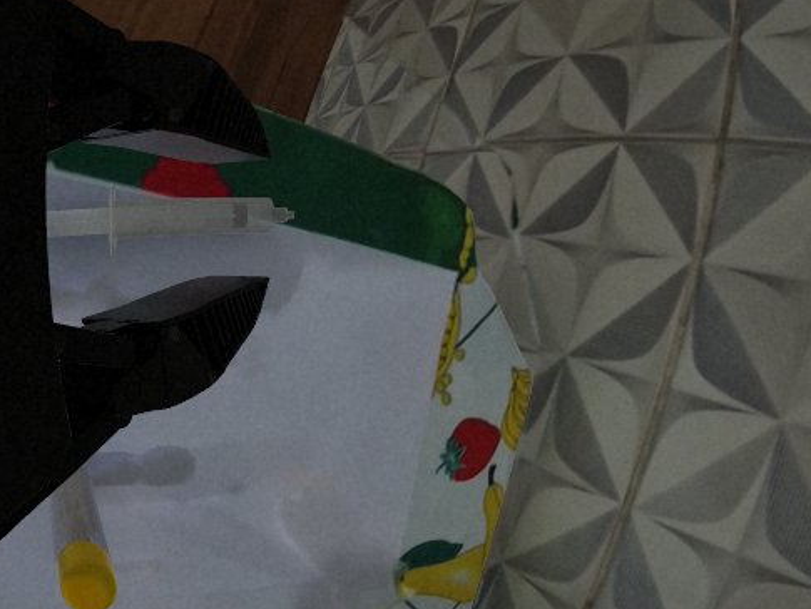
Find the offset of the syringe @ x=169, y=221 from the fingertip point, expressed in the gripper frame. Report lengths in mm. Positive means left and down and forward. 50, -1, 25
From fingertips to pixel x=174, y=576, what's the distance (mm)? 203
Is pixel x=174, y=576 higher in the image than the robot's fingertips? no
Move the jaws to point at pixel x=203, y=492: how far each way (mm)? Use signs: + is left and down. 64, 137
